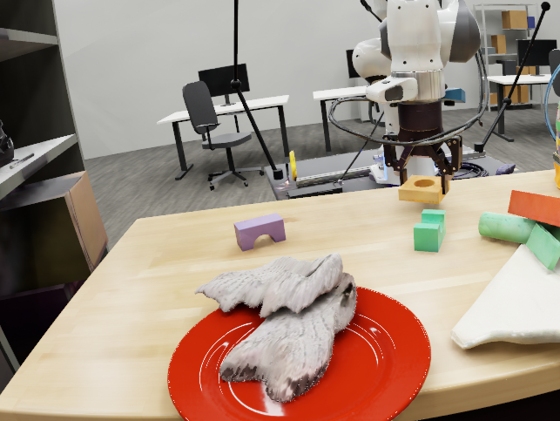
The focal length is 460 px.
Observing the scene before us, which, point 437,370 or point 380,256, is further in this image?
point 380,256

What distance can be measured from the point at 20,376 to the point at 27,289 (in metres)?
0.861

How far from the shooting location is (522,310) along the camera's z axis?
0.441 m

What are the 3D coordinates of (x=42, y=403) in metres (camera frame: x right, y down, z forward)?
(-0.261, 0.206, 0.422)

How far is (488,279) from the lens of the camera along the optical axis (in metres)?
0.535

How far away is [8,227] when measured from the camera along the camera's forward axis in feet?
3.689

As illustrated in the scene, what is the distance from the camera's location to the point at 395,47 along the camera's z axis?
67.5 centimetres

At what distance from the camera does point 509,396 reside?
0.380 metres

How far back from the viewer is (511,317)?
437 millimetres

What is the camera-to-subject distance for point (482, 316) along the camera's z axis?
1.445ft

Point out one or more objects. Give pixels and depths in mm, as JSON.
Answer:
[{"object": "grey cloth", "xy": [288, 302], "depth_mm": 475}, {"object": "light orange block", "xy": [433, 188], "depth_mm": 750}, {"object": "red arch block", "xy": [527, 208], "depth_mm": 576}]

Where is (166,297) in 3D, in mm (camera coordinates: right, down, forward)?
(-158, 120, 617)

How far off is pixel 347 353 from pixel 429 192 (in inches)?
15.39

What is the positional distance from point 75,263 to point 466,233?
1.032 m

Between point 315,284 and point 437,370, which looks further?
point 315,284

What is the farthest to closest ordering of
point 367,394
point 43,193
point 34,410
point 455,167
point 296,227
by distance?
point 43,193 → point 296,227 → point 455,167 → point 34,410 → point 367,394

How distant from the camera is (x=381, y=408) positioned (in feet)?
1.124

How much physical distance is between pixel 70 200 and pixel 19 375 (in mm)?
777
